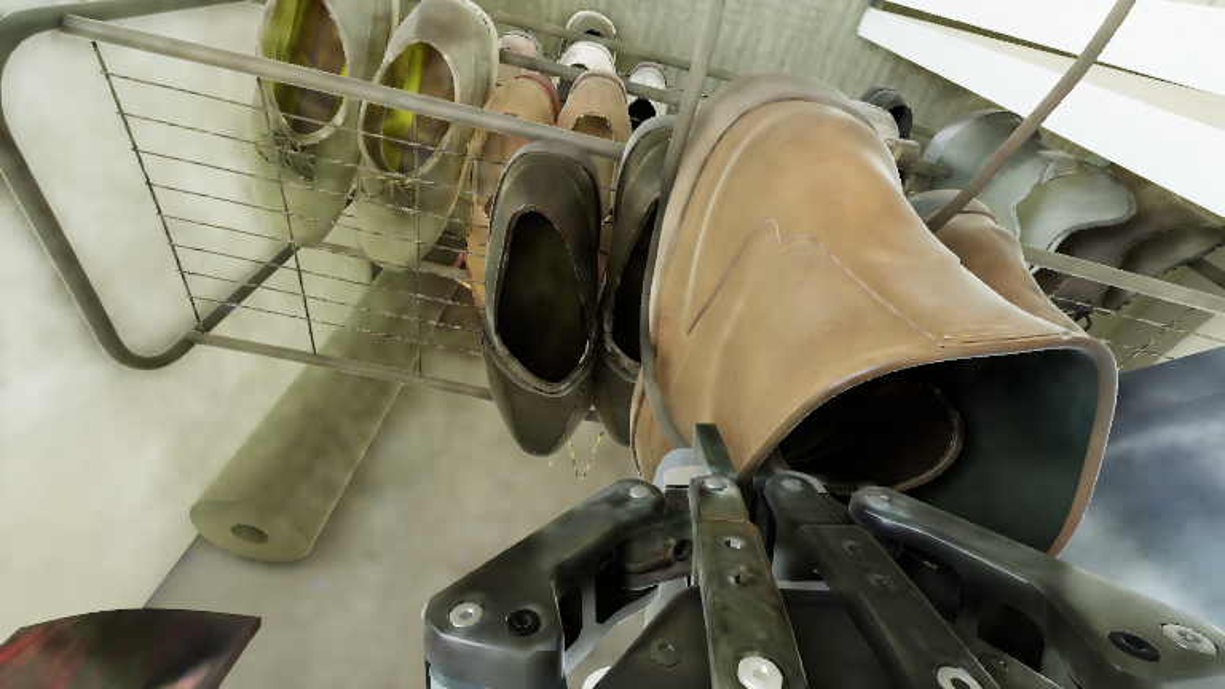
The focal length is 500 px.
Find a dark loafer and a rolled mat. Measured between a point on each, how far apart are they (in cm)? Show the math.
Dark loafer: pixel (554, 322), depth ≈ 42.7 cm
Rolled mat: pixel (270, 522), depth ≈ 53.8 cm
Offset in the image plane ≈ 37.7 cm
Depth offset = 53.8 - 42.7 = 11.1 cm
Distance = √(offset in the image plane² + depth offset²) = √(37.7² + 11.1²) = 39.3 cm
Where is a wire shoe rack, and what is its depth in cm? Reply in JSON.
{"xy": [35, 18], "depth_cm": 31.6}
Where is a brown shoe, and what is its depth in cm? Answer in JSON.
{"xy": [780, 240], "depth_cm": 15.2}
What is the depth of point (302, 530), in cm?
54.9
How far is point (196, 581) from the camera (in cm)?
57.1
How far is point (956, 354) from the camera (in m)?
0.098
